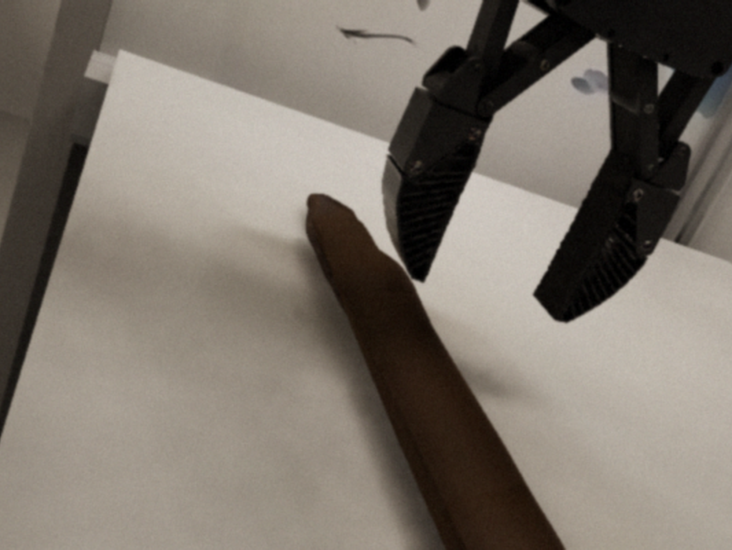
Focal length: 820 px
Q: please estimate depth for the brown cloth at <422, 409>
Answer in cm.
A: 28.4 centimeters.
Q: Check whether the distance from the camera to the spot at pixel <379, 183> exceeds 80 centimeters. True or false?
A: False.
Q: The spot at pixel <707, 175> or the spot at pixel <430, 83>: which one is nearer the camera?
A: The spot at pixel <430, 83>.
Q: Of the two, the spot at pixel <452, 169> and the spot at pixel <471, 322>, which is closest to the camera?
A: The spot at pixel <452, 169>.
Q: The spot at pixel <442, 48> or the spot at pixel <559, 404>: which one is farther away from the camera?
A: The spot at pixel <442, 48>.
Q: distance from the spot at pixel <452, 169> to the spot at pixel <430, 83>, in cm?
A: 3.4 centimeters.
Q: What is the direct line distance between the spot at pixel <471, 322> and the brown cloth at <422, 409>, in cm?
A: 16.4 centimeters.
